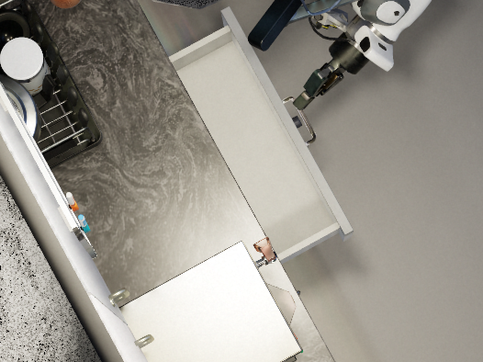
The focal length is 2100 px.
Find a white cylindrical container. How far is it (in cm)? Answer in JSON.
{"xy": [21, 67], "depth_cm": 369.2}
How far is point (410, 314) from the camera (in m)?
4.751
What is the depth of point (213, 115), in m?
4.121
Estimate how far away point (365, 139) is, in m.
4.789
